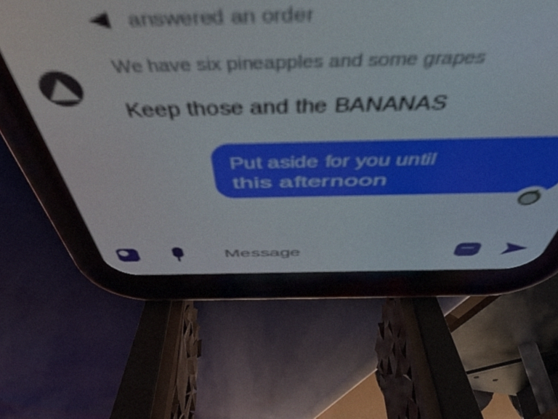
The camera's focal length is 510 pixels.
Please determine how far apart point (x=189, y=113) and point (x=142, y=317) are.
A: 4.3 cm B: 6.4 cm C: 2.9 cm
A
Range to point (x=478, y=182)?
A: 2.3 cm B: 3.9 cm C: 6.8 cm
C
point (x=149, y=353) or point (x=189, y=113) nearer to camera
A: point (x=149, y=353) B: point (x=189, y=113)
B
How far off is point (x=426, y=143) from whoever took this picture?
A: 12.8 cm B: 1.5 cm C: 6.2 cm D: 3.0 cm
C
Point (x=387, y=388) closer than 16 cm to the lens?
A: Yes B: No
A
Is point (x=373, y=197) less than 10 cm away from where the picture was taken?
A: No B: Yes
B
